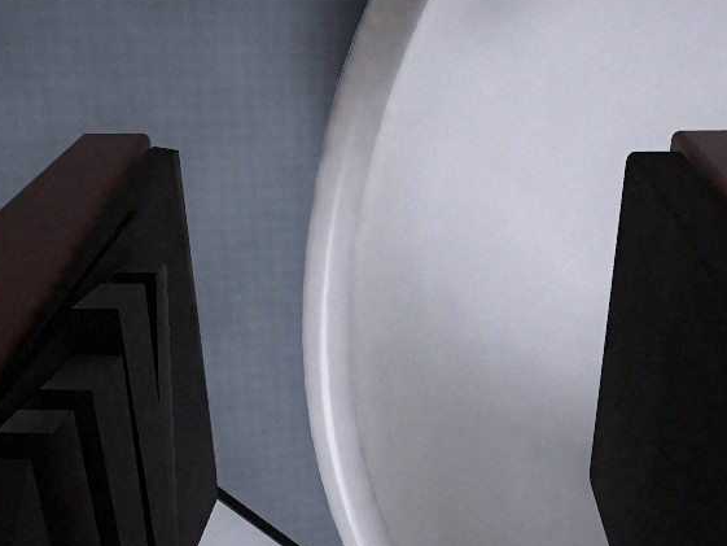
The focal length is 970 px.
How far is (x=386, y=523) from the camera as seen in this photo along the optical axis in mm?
84

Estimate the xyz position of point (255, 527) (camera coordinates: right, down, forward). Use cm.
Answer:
(-1.6, 3.7, 14.2)

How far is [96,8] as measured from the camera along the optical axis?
11.5 cm

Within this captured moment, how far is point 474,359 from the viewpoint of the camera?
0.400 ft

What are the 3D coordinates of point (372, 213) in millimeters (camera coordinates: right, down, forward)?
(1, -6, 97)

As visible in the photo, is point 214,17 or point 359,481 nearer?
point 359,481

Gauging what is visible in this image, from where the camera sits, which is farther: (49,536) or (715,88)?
(715,88)

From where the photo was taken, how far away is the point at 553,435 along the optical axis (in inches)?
5.03

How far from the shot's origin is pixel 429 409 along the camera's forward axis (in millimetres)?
111

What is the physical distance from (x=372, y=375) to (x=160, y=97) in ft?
0.158

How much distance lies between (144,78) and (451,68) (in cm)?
3.8

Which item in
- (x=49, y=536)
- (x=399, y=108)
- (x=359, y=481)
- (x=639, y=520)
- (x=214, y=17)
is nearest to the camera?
(x=49, y=536)

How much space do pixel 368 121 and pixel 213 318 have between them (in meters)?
0.067

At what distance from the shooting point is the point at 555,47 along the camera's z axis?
0.385 feet

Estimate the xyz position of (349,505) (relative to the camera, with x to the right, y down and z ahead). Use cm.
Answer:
(-0.1, 1.9, 7.8)

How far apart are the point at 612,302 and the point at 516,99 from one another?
6.0 centimetres

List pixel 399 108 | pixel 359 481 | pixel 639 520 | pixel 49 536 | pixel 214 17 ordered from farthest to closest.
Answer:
1. pixel 214 17
2. pixel 399 108
3. pixel 359 481
4. pixel 639 520
5. pixel 49 536

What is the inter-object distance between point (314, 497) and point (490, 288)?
4.2cm

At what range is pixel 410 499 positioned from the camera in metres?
0.096

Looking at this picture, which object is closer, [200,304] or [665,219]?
[665,219]

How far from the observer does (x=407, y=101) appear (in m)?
0.101

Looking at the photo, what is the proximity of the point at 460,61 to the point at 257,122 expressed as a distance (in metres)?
0.029

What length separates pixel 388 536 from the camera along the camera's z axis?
0.082 metres
